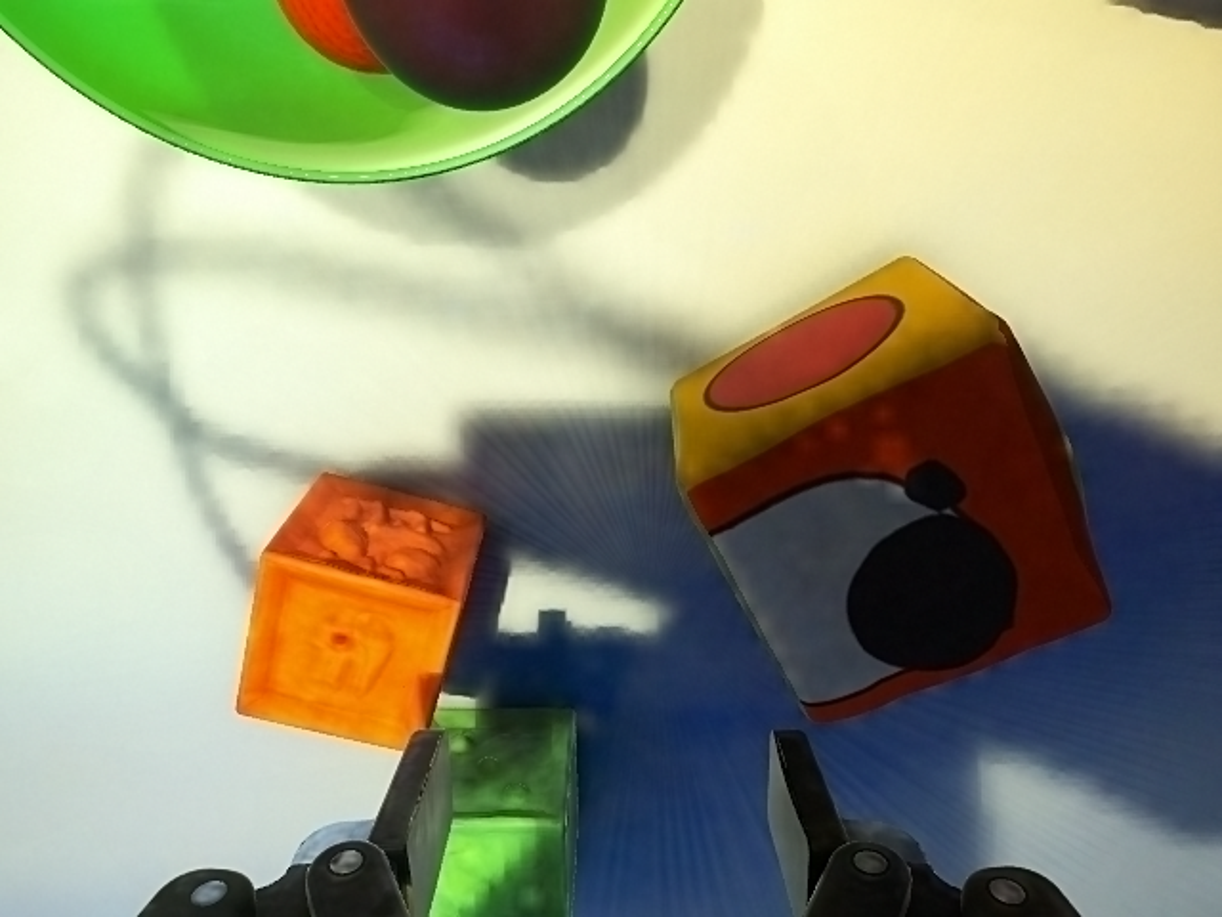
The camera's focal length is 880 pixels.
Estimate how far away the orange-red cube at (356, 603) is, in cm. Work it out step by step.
Physical span ~ 7.4 cm
Opposite edges: (323, 733), (386, 487)
Apparent span = sqrt((386 - 323)**2 + (733 - 487)**2) = 254 px
Depth = focal length * physical span / apparent span = 880 * 7.4 / 254 = 25.6 cm
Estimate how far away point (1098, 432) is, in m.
0.273
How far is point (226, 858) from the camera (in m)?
0.338
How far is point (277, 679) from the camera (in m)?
0.244
